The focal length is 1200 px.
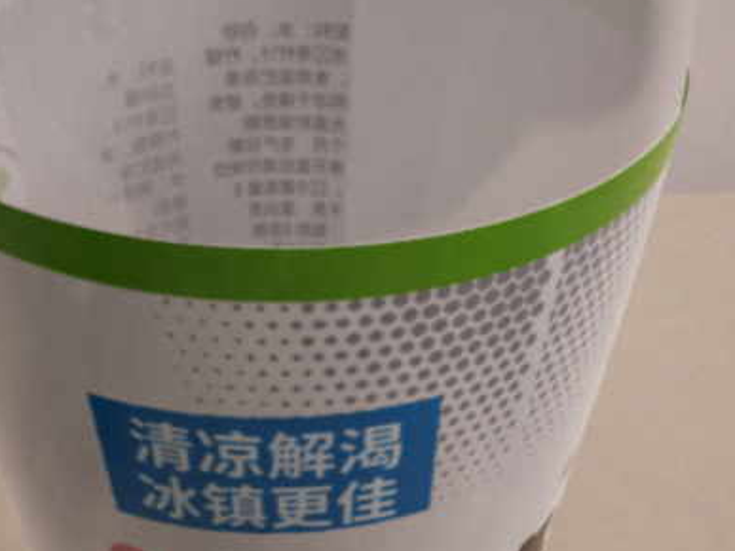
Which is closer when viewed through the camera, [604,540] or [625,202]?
[625,202]

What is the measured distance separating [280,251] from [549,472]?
0.138ft

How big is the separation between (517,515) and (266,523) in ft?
0.082

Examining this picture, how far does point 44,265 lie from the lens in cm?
8.1

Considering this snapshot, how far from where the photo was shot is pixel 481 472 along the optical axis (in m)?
0.096

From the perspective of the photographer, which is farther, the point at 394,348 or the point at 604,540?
the point at 604,540

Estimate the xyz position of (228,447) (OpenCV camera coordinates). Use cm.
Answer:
(-1.0, 1.3, 8.8)

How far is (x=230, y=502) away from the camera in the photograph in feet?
0.301

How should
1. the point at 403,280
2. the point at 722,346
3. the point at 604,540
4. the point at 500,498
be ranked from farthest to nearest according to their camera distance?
the point at 722,346
the point at 604,540
the point at 500,498
the point at 403,280

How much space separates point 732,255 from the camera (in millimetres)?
326

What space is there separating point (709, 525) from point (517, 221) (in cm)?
18.2

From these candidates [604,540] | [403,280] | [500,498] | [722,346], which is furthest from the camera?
[722,346]

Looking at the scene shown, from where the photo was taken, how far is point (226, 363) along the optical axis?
0.082m

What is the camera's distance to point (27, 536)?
0.114 m

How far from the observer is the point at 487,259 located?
0.081 meters

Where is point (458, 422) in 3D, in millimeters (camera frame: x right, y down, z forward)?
(7, 11, 90)

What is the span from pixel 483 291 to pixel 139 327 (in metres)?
0.024

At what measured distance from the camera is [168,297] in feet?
0.259

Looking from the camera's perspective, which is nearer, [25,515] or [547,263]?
[547,263]

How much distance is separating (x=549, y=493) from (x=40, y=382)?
0.157 ft

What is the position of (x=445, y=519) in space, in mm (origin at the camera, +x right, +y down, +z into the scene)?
(6, 20, 98)

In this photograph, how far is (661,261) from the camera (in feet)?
1.057
